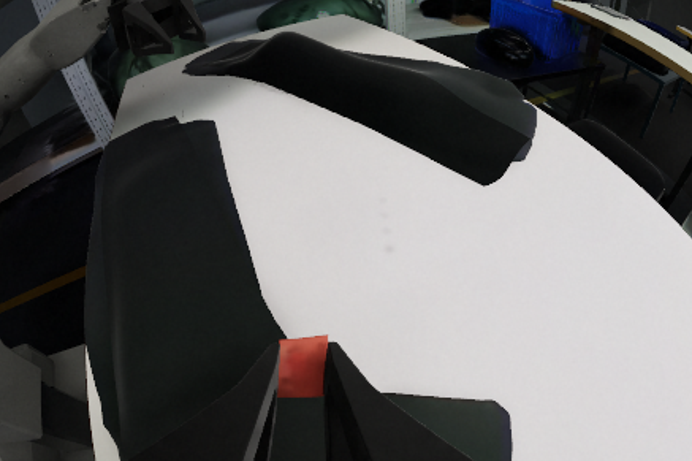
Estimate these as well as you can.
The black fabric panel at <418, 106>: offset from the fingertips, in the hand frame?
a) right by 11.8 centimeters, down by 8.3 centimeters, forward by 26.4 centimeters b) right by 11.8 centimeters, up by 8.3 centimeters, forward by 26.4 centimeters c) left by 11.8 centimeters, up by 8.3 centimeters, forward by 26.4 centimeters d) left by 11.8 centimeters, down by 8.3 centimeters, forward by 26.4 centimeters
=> b)
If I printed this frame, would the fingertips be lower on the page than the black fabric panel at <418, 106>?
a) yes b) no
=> a)
